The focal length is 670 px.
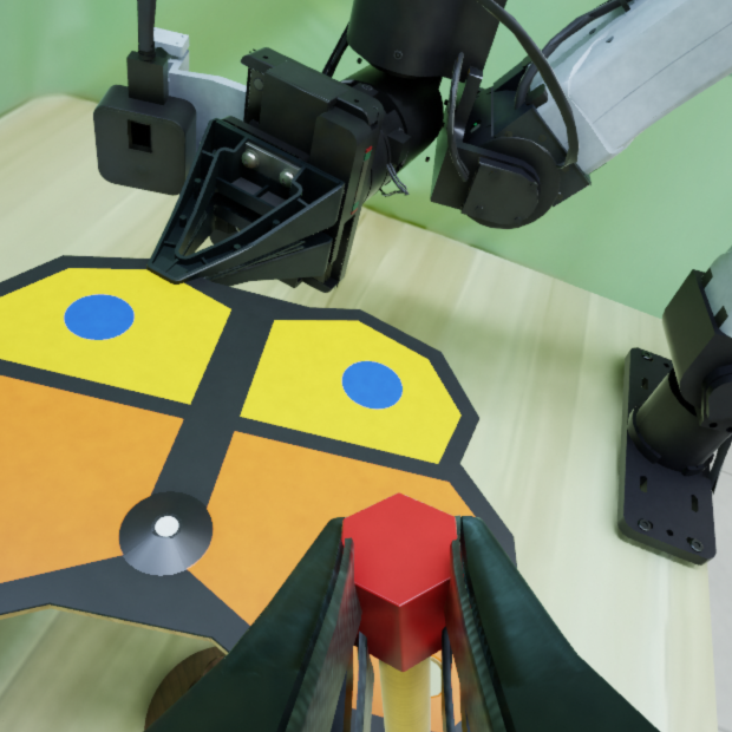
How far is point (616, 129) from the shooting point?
33.2 centimetres

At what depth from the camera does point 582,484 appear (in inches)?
20.20

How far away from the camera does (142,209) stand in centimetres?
62.1

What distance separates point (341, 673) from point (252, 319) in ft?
0.612

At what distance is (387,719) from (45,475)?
12.4 cm

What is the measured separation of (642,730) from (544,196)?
13.35 inches

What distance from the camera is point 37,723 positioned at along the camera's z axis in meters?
0.346

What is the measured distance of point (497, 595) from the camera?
72 mm

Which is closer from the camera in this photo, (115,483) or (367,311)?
(115,483)

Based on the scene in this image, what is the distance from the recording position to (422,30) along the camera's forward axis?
31.1 centimetres

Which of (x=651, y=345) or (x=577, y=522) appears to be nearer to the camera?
(x=577, y=522)

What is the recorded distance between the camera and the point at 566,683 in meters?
0.057

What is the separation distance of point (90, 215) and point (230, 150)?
37.1cm

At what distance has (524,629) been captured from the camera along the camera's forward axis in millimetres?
65

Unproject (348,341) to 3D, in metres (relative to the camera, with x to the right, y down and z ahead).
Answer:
(-0.006, -0.009, 0.250)

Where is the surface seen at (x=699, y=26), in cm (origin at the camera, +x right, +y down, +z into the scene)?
(15.3, -15.6, 29.7)

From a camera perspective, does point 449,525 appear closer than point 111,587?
Yes
